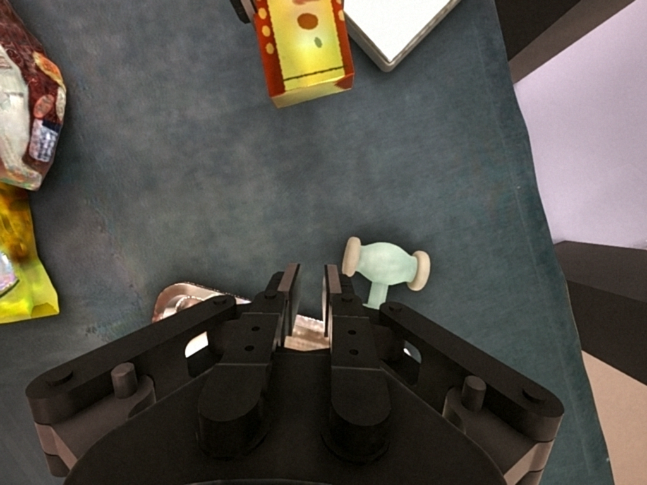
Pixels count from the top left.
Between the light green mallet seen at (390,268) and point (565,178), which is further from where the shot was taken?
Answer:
That would be point (565,178).
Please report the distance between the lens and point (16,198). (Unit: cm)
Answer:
The camera is 26.5 centimetres from point (16,198).
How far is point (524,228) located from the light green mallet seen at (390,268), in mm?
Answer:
Straight line: 136 millimetres.
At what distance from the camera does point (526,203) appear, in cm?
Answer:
Roughly 26.0 centimetres.
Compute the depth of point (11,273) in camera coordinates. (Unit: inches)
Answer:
Depth: 9.7 inches.
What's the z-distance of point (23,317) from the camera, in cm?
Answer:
About 26.2 centimetres from the camera.
